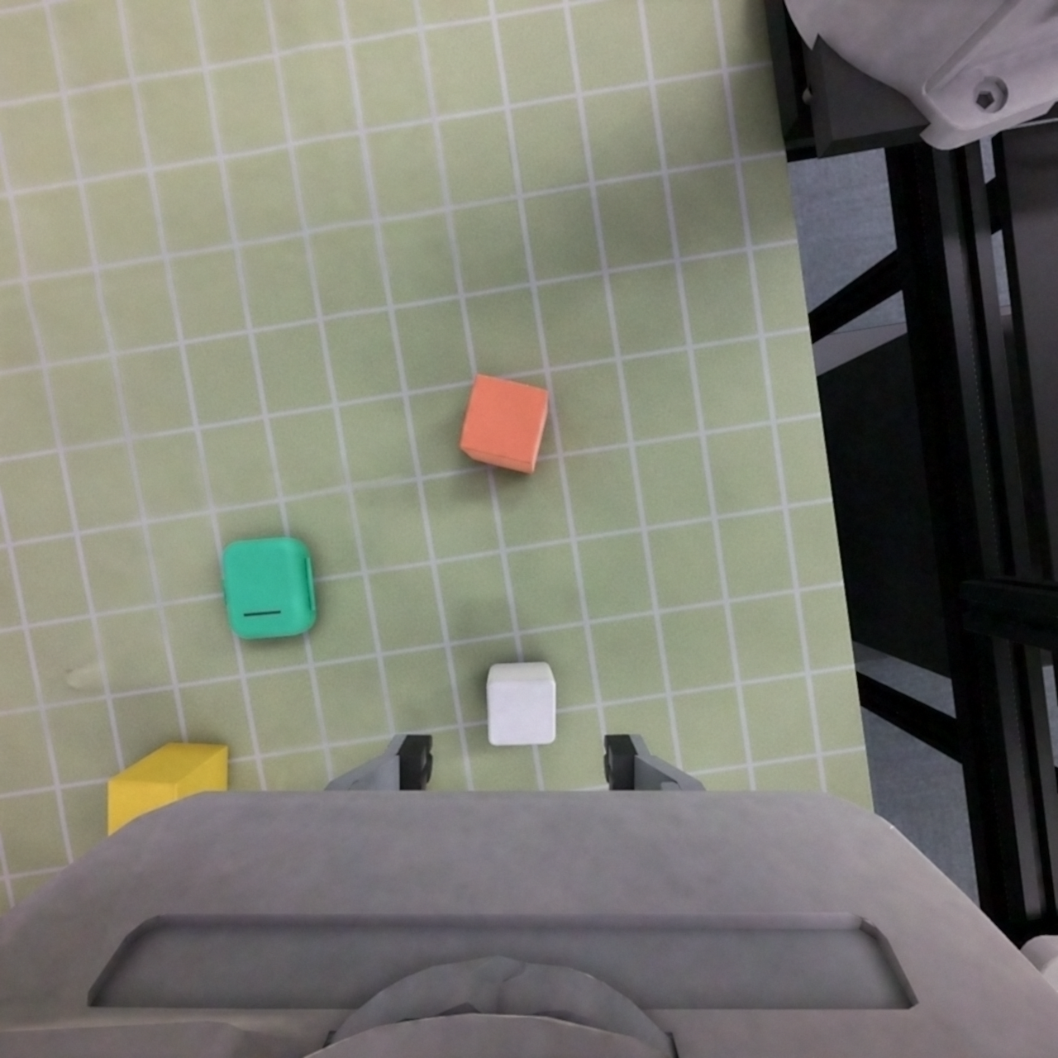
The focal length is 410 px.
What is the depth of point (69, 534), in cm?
22.7
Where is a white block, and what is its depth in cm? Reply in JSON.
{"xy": [528, 700], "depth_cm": 19.7}
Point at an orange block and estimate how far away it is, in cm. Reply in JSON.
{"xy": [512, 433], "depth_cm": 19.0}
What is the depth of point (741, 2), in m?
0.21
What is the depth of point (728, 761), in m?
0.23
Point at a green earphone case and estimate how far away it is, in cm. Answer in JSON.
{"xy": [269, 593], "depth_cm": 20.8}
